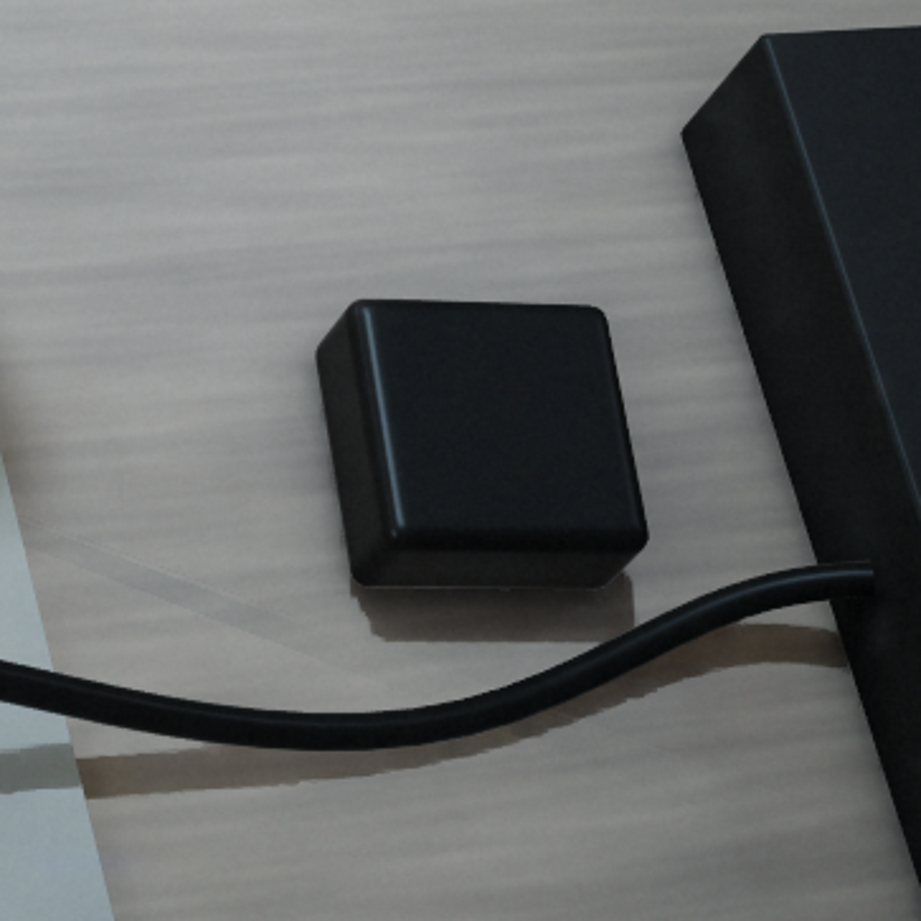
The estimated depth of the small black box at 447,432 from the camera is 6 ft.
